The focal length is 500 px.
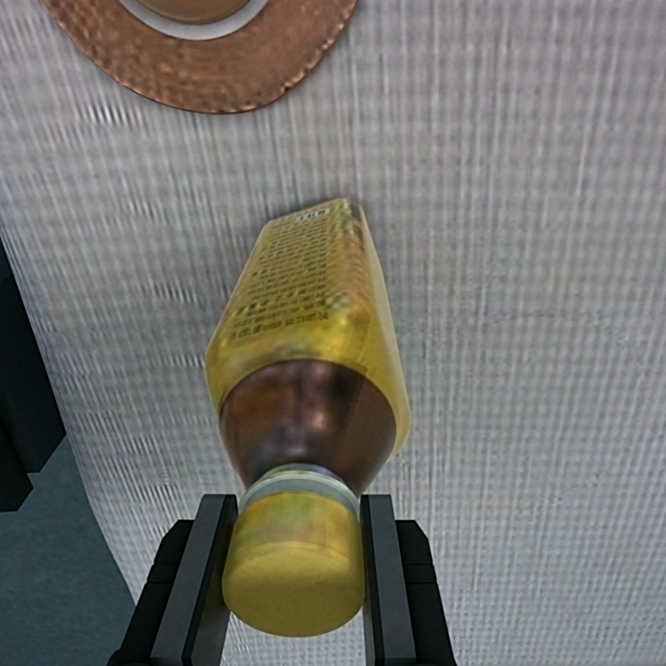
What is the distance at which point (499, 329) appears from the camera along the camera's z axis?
1.064 ft

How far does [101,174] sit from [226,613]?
248 mm

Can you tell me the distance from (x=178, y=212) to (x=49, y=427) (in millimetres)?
227

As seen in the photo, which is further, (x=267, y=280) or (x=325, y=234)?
(x=325, y=234)

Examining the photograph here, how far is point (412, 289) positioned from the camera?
310 millimetres

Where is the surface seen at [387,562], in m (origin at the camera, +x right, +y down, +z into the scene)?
(0.010, 0.044, 0.095)

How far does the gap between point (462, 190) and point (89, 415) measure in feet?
0.95

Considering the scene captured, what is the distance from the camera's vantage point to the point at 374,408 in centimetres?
13.3

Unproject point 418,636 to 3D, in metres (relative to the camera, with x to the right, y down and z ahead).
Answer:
(0.015, 0.053, 0.086)

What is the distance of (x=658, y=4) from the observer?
0.793 feet

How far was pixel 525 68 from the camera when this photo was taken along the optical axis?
0.25 m

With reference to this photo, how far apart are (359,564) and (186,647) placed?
3.5cm

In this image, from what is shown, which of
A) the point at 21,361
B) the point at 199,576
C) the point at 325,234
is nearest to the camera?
the point at 199,576

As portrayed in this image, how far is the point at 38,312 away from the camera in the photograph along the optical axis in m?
0.31

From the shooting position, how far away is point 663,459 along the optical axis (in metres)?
0.38

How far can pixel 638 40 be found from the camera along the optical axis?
0.25 m

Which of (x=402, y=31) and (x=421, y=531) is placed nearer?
(x=421, y=531)
